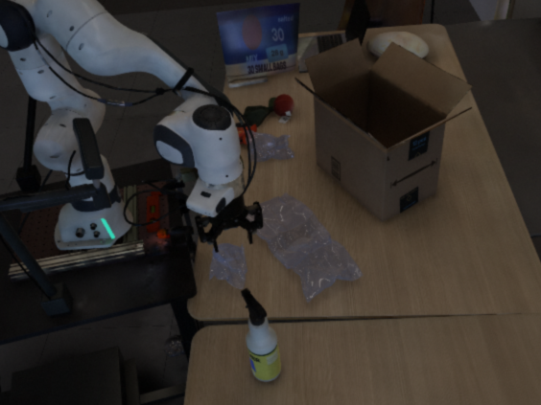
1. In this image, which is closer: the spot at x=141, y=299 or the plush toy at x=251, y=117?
spot at x=141, y=299
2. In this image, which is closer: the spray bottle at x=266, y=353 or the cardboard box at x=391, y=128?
spray bottle
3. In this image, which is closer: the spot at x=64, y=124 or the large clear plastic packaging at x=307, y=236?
spot at x=64, y=124
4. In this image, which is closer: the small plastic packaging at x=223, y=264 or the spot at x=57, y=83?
spot at x=57, y=83
